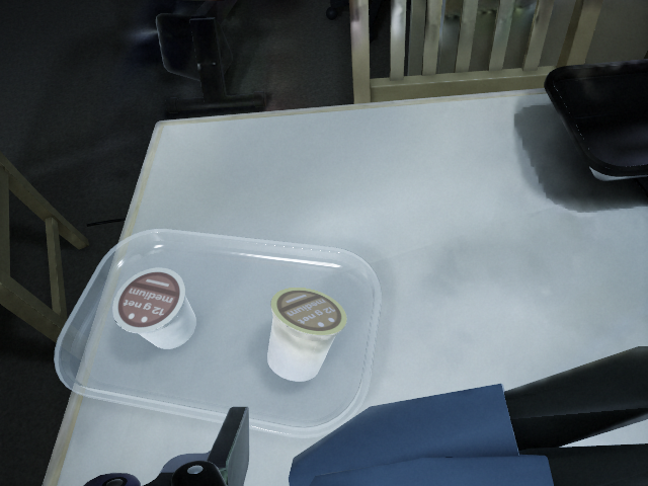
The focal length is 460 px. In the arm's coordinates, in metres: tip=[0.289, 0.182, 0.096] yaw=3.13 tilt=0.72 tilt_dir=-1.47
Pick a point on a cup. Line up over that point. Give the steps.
Cup: pixel (294, 327)
Spot straight below the gripper: (354, 480)
Offset right in the picture ≈ -0.030 m
Offset up in the picture ≈ 0.074 m
Picture right, in the arm's axes = (cos(yaw), sin(yaw)) = (cos(3.13), sin(3.13)) = (-1.000, 0.012)
Picture up, in the arm's axes = (-sin(yaw), cos(yaw)) = (-0.012, -1.000)
Move = offset right · picture right + offset up · picture up = -0.030 · (-1.000, 0.012) + 0.074 · (-0.012, -1.000) = (0.029, -0.074) m
Goal = tip + move = (0.289, 0.182) + (0.029, -0.074) = (0.318, 0.108) m
Length of the move = √(0.029² + (-0.074)²) = 0.079 m
Lined up before moving (within 0.02 m)? 0.079 ≥ 0.02, so no
